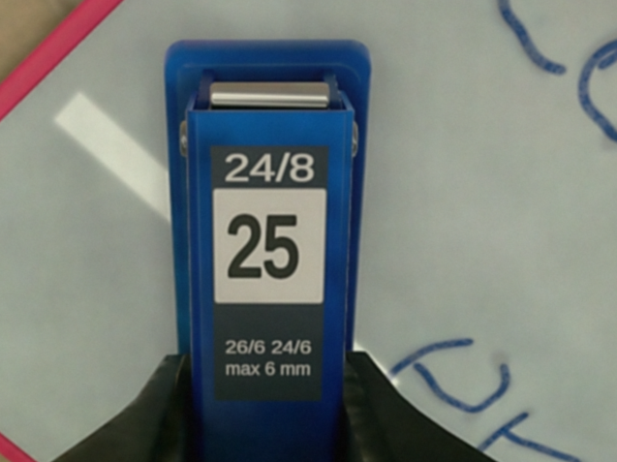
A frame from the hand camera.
<question>Say how much deeper the surface at 113,275 sits than the surface at 377,368. Use mm.</question>
<answer>Just about 63 mm.</answer>
<question>Say how much deeper the surface at 496,25 sits than the surface at 257,84. Use mm.</question>
<answer>Just about 72 mm.</answer>
<question>Say how much deeper the surface at 115,84 sits than the blue stapler near 271,254. Use mm.</question>
<answer>Just about 69 mm.</answer>
<question>Give me the range from the camera to the surface at 324,442. Use mm.</question>
<answer>143 mm.</answer>
